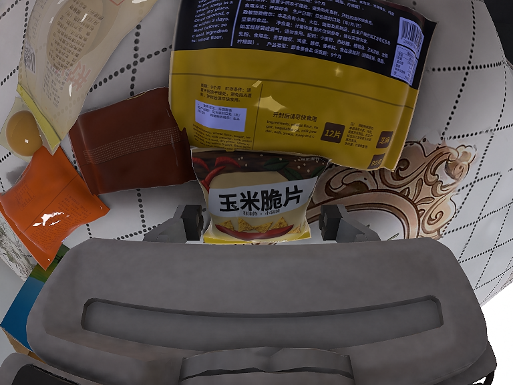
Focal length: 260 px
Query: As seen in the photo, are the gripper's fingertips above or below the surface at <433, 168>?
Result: Below
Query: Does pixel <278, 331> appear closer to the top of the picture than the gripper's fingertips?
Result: No
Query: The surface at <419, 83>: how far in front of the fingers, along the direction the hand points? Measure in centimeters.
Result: Approximately 1.9 cm
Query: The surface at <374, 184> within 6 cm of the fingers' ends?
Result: No
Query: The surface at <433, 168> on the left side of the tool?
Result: No
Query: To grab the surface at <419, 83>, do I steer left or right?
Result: Right
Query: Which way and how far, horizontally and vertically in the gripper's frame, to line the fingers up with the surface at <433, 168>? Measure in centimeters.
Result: Right 14.5 cm; up 2.2 cm
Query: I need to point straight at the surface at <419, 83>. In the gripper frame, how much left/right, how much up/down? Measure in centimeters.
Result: Right 10.6 cm; up 8.9 cm
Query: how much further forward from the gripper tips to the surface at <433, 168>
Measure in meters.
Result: Approximately 0.028 m
